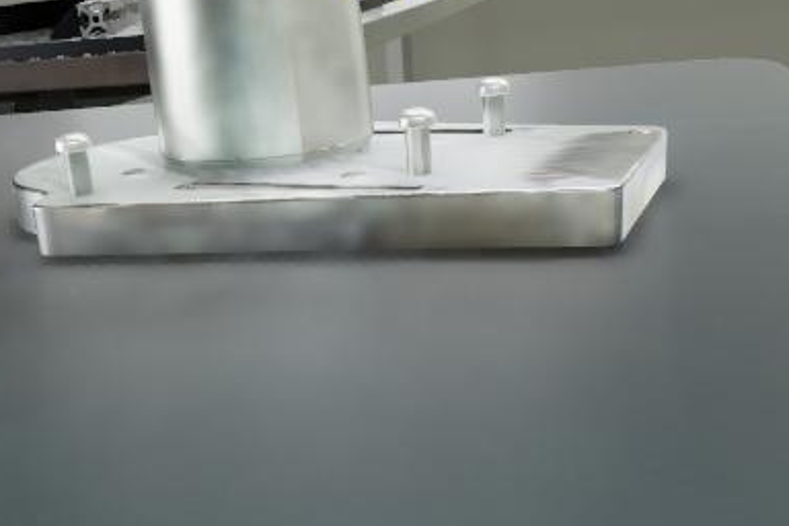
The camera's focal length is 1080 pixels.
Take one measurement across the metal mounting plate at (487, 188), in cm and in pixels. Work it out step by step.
True size: about 27.6 cm
Edges: (18, 172), (665, 160)
Size in the image = sqrt((665 - 18)^2 + (172 - 160)^2) = 647 px
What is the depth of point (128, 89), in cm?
110.7
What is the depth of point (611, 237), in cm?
35.3
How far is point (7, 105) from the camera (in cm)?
101.0
